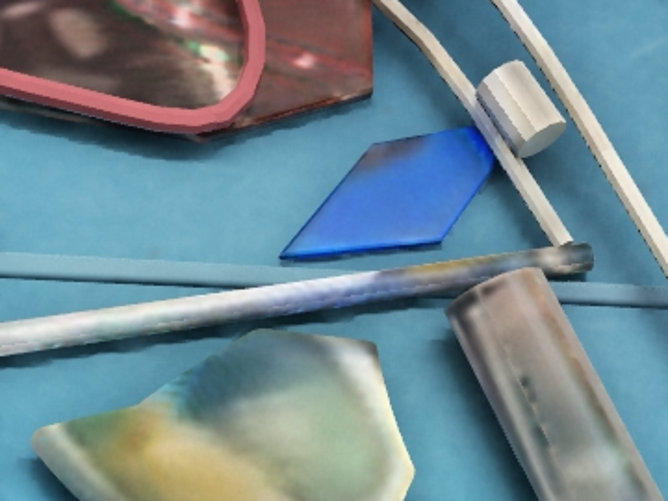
Relative to the camera, the flat blue shard at [444, 180] sits at a depth of twenty-nine centimetres.
Relative to the camera, the thin straight rod at [242, 299] sits at a depth of twenty-seven centimetres.
Relative to the camera, point [86, 323] sits at a depth of twenty-six centimetres.
Relative to the camera, point [245, 69] sits at a depth of twenty-nine centimetres.
Relative to the camera, point [494, 214] sits at a depth of twenty-nine centimetres.
Relative to the camera, point [607, 121] sits at a depth of thirty-one centimetres.
Of point [448, 492] and point [464, 21], the one in front from the camera's view is point [448, 492].
The camera depth at point [561, 132] is twenty-nine centimetres.
